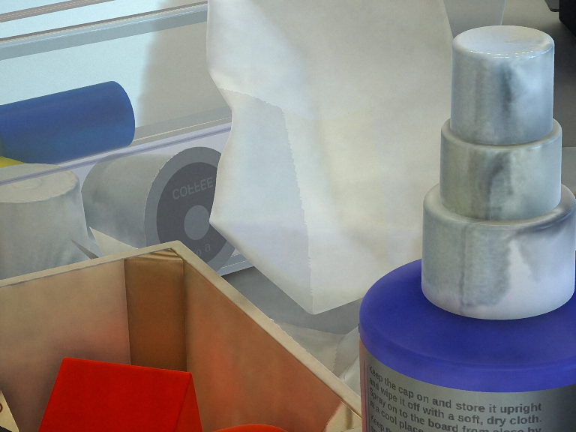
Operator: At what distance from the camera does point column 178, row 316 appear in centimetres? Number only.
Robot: 54
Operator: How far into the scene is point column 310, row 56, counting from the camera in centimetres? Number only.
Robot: 55
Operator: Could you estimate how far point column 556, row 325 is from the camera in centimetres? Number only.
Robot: 31
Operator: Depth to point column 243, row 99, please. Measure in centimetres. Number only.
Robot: 54
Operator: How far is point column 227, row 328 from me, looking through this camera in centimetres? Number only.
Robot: 51
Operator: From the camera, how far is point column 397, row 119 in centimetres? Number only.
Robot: 53
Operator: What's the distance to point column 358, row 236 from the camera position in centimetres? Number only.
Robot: 52
